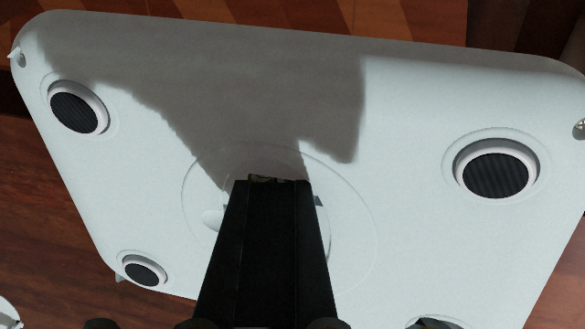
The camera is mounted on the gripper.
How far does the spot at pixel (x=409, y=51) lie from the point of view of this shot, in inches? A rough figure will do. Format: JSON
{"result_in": 5}
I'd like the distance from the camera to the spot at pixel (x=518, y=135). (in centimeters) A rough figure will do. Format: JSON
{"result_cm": 12}
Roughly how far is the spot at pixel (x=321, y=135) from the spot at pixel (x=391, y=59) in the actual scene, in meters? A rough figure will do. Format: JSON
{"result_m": 0.03}
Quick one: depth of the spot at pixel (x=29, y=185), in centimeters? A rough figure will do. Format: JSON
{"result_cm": 22}
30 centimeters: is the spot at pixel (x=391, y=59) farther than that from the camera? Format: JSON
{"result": false}
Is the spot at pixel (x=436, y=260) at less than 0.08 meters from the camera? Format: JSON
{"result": false}
